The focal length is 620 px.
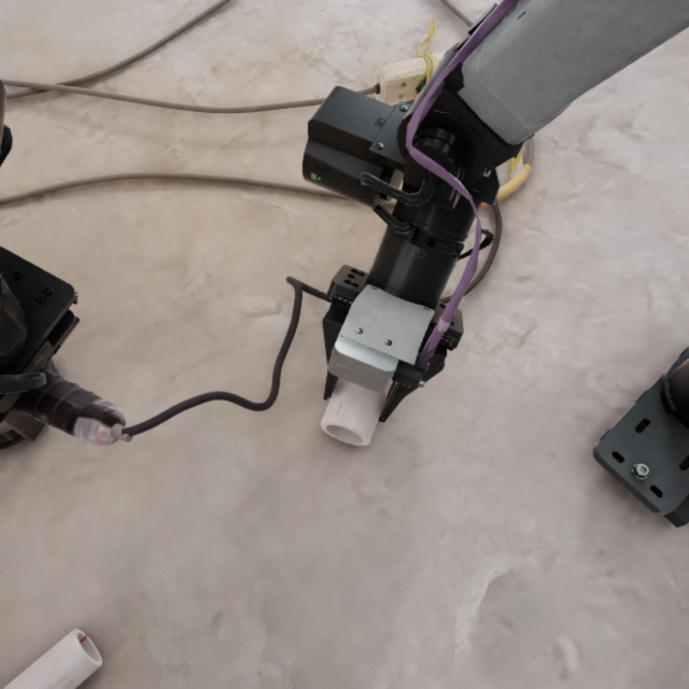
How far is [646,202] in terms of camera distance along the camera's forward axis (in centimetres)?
63.0

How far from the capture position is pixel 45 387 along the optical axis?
40.3 centimetres

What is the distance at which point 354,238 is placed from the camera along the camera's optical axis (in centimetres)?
60.6

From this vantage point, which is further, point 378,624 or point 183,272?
point 183,272

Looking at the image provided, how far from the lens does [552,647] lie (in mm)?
449

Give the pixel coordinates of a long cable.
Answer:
(297, 187)

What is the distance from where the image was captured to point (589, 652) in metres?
0.447

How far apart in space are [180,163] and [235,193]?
0.072 m

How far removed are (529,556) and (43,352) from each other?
0.372 metres

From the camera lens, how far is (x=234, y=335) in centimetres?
55.8

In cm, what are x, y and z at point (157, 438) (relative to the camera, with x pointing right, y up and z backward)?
(-15.5, -7.8, -51.4)

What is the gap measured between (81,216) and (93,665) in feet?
1.329

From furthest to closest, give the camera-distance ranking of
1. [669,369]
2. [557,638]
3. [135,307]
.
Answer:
1. [135,307]
2. [669,369]
3. [557,638]

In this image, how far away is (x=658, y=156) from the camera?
658 millimetres

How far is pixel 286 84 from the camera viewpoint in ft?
2.292

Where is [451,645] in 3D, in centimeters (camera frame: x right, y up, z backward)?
(7.7, -21.8, -44.8)

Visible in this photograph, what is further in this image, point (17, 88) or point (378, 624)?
point (17, 88)

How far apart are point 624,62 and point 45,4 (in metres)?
0.738
